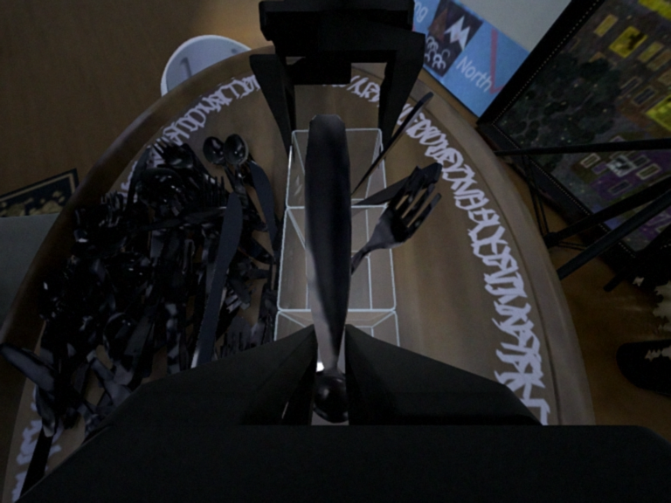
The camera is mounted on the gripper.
<question>Checking: how far is the black tripod stand near (659, 189) from my camera right now? Reply in plain English.</question>
<answer>379 millimeters, roughly.</answer>
<question>From where the camera sits, does point (315, 17) lie nearer than point (170, 141)? Return a boolean.</question>
<answer>true</answer>
<question>Tell me the distance from the viewpoint to point (327, 341). Reply in plain English.</question>
<answer>89 millimeters, roughly.</answer>
<question>Point (418, 7) vs the black fork near (392, 222), which is nearer the lens? Reply in plain English.</question>
<answer>The black fork near (392, 222), I think.</answer>
<question>Point (315, 17) is how far from the black tripod stand near (659, 189)? Reply in plain English.</question>
<answer>My estimate is 562 millimeters.</answer>
